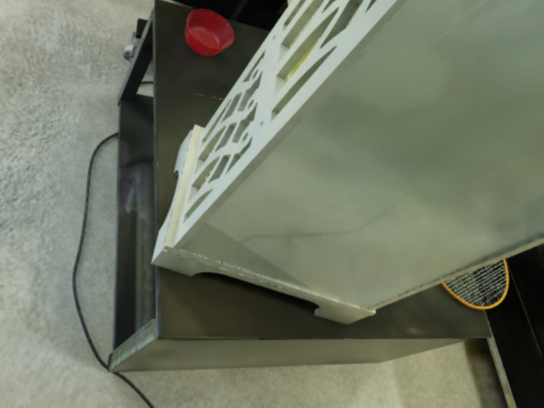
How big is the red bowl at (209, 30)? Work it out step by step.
True size ≈ 11.7 cm
Edge pixels: (188, 14), (223, 49)
Apparent size = sqrt((223 - 188)^2 + (49 - 14)^2) = 49 px
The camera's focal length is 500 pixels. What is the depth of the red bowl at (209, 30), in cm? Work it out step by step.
Distance = focal length * true size / apparent size = 500 * 11.7 / 49 = 119.4 cm
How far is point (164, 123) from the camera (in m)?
1.027
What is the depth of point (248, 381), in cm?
126.0
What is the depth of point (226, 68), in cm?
118.2
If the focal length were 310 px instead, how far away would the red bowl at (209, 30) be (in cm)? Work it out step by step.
Distance = focal length * true size / apparent size = 310 * 11.7 / 49 = 74.0 cm
